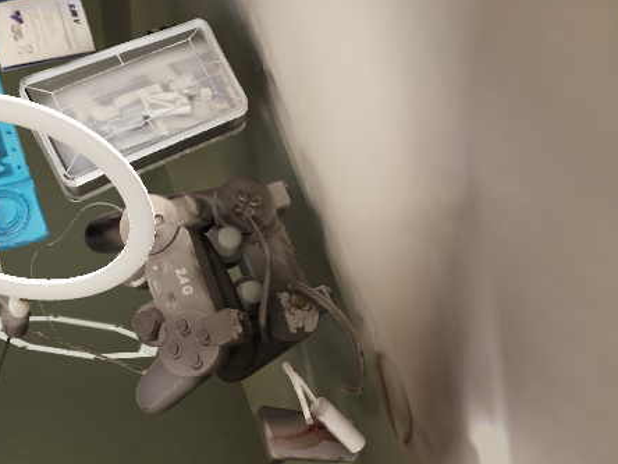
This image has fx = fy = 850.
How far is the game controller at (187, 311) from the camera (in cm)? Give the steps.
True size ≈ 13.4 cm
Edges: (171, 199), (198, 387)
Size in the image = √((198 − 171)² + (387 − 199)²) = 190 px
Distance from the camera = focal length × true size ÷ size in the image = 850 × 13.4 ÷ 190 = 59.9 cm
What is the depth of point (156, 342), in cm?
59.9
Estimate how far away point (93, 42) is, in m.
0.699
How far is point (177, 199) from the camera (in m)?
0.600
